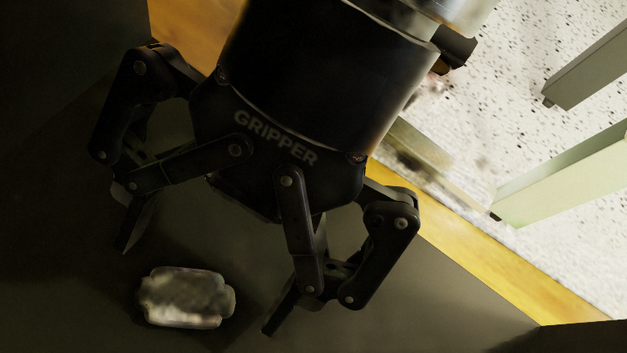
[request] Distance from camera to point (215, 16) minus distance to the grey stone at pixel (184, 306): what is it?
[reply] roughly 100.1 centimetres
[request] Compute the norm of the vector from the grey stone at pixel (184, 306) to point (478, 265).
[reply] roughly 106.3 centimetres
[request] closest to cam between point (567, 11) and point (478, 265)?
[reply] point (478, 265)
[request] depth of point (519, 321)
[reply] roughly 29.5 centimetres
[request] Distance from point (519, 321) to point (451, 148)?
[reply] roughly 101.5 centimetres
[request] Would you say point (582, 262) sits under 62 centimetres away from the camera? Answer yes or no.
[reply] no
[request] What depth does the camera see point (451, 148) at?
[reply] roughly 126.0 centimetres
[request] Judge whether point (331, 345) lies more than 40 centimetres away from the camera. Answer yes or no.
[reply] no
